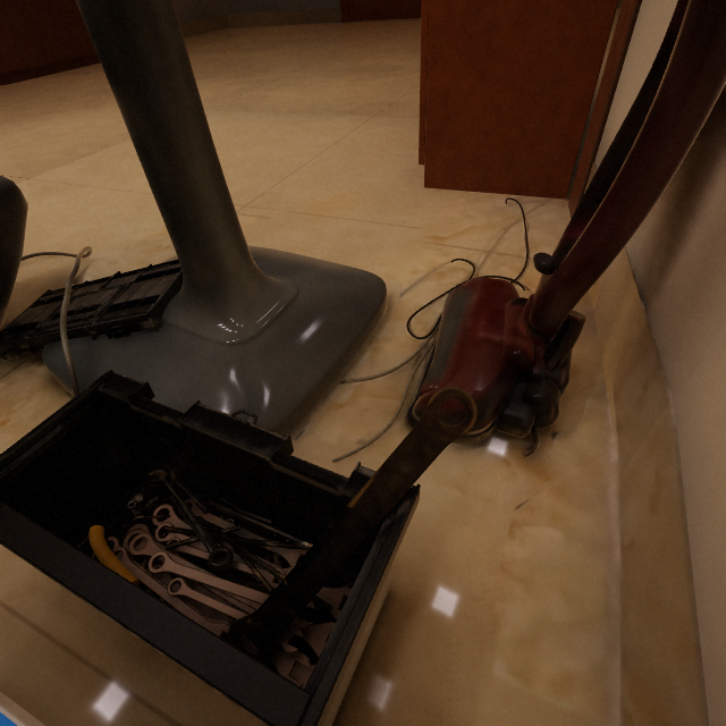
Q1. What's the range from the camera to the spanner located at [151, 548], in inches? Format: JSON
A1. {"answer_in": 14.3}

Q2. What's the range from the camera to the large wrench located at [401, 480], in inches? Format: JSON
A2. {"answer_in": 11.0}

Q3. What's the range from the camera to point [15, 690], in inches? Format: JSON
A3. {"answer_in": 12.9}

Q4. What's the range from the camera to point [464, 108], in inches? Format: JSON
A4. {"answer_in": 33.6}

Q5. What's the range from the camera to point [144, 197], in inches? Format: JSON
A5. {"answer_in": 42.4}

